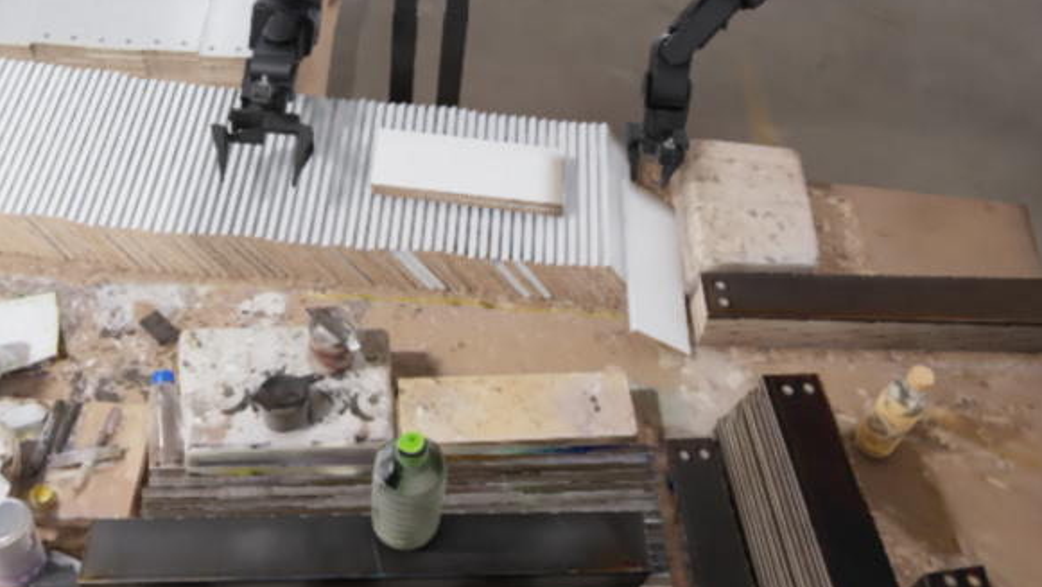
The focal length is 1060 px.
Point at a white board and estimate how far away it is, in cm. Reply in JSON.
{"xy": [115, 26], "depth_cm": 262.0}
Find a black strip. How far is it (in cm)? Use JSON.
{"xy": [318, 550], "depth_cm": 122.4}
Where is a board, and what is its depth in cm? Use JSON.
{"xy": [660, 232], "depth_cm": 176.3}
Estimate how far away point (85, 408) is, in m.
1.445
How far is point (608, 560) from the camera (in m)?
1.257
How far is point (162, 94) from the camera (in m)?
1.720
